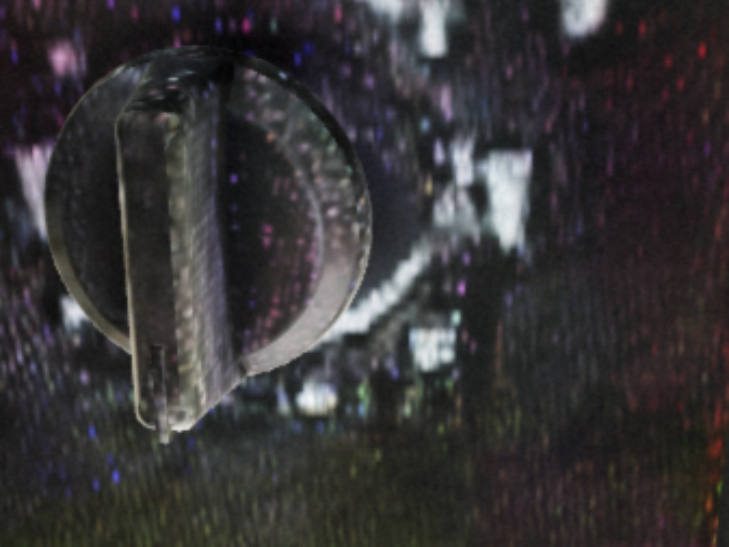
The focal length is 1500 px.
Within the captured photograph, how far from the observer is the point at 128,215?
0.560ft

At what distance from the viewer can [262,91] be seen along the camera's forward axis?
18.3 cm

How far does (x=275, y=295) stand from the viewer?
18.9 cm

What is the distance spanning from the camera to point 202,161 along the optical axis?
17.6cm

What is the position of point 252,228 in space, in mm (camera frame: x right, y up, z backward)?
(-14, 6, -186)

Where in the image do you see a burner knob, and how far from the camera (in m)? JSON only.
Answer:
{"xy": [275, 221], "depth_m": 0.186}

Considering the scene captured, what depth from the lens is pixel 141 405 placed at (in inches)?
7.07

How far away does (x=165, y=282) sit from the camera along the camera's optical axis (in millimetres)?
173

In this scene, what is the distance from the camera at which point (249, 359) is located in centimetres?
19.5

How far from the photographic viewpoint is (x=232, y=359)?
0.632 feet

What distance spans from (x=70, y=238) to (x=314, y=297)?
0.105 feet

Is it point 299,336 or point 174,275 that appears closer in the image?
point 174,275

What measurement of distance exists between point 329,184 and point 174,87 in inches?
0.93

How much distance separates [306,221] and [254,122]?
0.014 meters

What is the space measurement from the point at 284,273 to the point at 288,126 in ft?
0.061

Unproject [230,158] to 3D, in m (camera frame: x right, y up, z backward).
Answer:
(-0.016, 0.014, -0.183)
